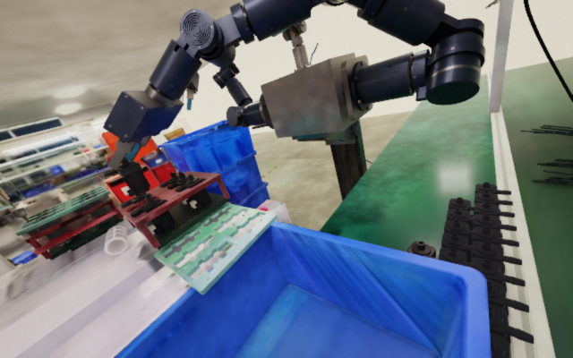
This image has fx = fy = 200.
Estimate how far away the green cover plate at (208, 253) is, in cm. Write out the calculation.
Physical size ≈ 19.5 cm
Edge pixels: (178, 275), (244, 206)
Size in the image = √((244 - 178)² + (275 - 206)²) = 95 px
Depth = focal length × physical size / size in the image = 200 × 19.5 / 95 = 41.1 cm
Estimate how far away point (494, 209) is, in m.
0.441
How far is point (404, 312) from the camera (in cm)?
29.4
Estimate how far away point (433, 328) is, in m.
0.275
